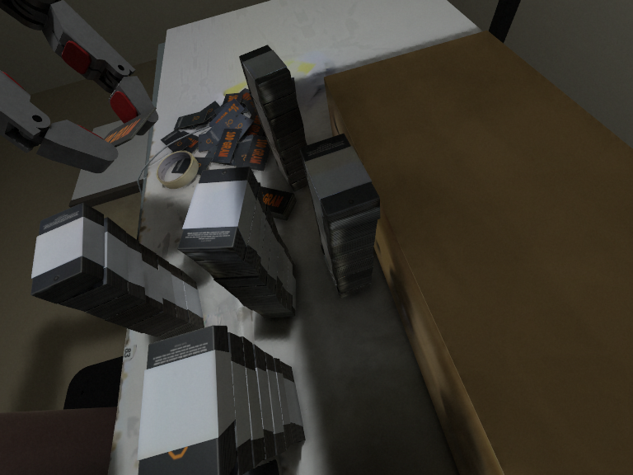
What's the depth of the point at 194,202 in this frame, in inches? Roughly is fine. Return JSON. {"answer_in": 10}
The point at 447,212 or the point at 2,445, which one's closer? Return JSON. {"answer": "point at 447,212"}
Is the point at 447,444 at a shallower depth than the point at 443,100? Return JSON. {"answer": true}
So how far is the point at 443,100 from the point at 447,212, in inches? Roughly is fine. Return JSON. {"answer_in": 8}
The point at 359,319: less than 26in from camera? Return JSON. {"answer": true}
Checking: how far is the point at 208,316 from my camera right now, in inches? Roughly is fine. Return JSON. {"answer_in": 18}
